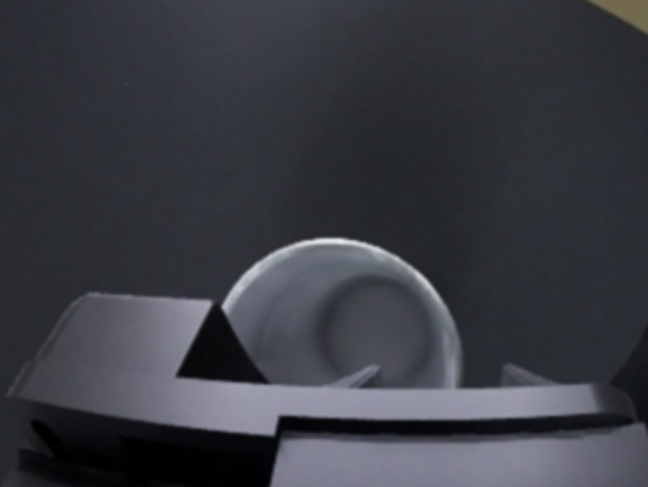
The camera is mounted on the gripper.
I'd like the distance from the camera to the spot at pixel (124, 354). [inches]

2.0 inches.

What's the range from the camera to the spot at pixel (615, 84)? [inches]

10.6 inches.

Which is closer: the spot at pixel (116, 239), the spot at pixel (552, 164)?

The spot at pixel (552, 164).

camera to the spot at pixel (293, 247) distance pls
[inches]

6.8 inches.

